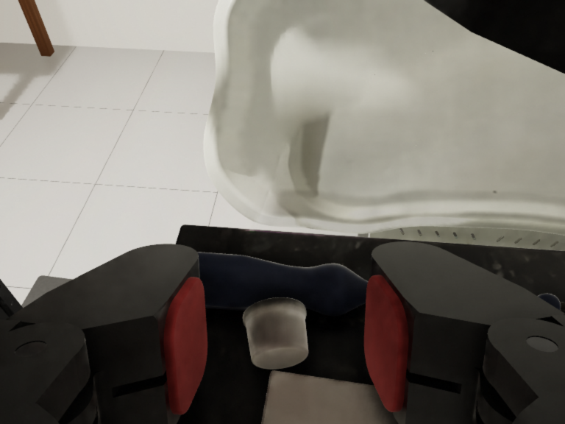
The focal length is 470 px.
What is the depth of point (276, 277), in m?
0.184
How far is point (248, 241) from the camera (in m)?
0.220
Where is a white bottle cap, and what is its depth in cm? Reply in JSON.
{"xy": [268, 350], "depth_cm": 16.2}
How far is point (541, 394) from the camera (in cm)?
8.4
